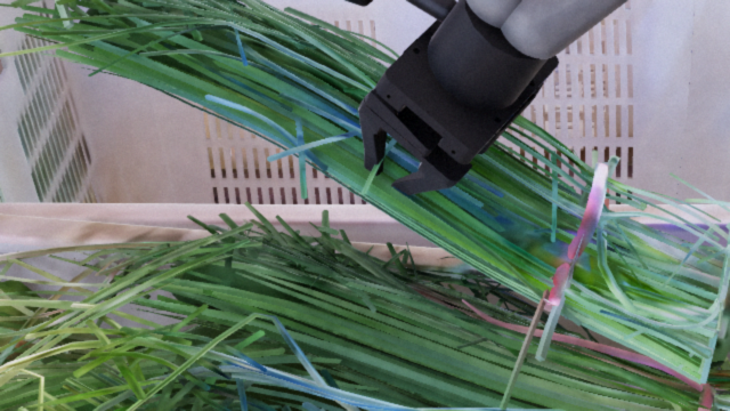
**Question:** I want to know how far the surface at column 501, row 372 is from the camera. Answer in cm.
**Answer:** roughly 103.8cm

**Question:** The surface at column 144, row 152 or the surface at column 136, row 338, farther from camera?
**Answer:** the surface at column 144, row 152

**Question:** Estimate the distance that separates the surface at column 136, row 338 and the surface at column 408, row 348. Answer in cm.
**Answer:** roughly 16.4cm

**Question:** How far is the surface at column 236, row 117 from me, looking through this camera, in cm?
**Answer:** roughly 103.4cm

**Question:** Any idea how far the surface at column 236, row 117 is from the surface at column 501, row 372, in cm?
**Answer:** roughly 21.3cm

